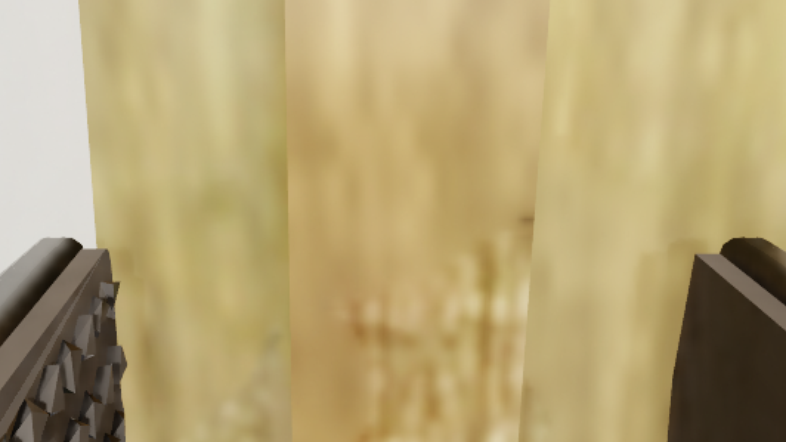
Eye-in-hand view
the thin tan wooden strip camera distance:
3 inches.
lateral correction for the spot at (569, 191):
Right.
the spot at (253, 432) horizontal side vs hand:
Left.
